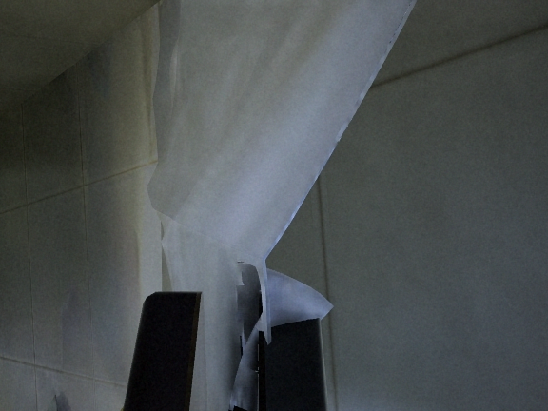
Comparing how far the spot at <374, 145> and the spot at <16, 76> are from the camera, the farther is the spot at <16, 76>.
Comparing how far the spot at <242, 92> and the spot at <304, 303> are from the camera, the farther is the spot at <242, 92>.
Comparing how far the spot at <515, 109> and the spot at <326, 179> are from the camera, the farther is the spot at <326, 179>.
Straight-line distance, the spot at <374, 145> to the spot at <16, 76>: 303mm.
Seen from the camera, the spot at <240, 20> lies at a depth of 176mm.
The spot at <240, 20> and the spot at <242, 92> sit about 29mm from each other.
